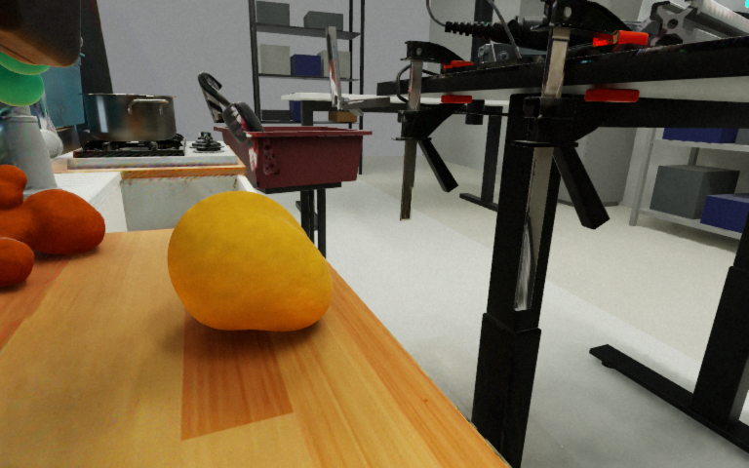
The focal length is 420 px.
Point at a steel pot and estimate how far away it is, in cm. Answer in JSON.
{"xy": [110, 118], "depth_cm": 57.6}
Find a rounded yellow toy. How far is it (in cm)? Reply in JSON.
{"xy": [215, 248], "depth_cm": 13.5}
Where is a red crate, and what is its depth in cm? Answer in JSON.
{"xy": [324, 156], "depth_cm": 127.3}
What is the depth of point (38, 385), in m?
0.132
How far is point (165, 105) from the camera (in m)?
0.616
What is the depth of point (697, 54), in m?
0.260
